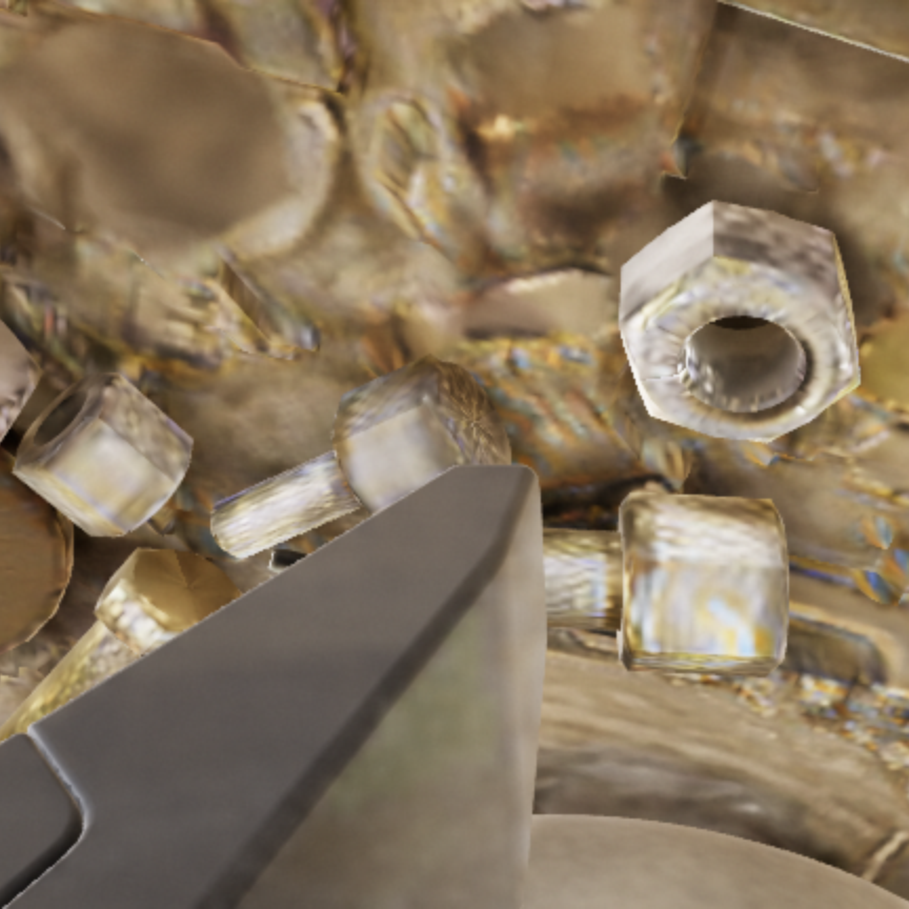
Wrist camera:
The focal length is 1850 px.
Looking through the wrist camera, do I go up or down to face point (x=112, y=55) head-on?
up

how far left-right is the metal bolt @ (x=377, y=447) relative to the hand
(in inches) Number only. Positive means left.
1.0

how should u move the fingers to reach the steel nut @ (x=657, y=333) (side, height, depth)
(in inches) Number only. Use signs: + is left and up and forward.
0.3, 0.1, 1.0

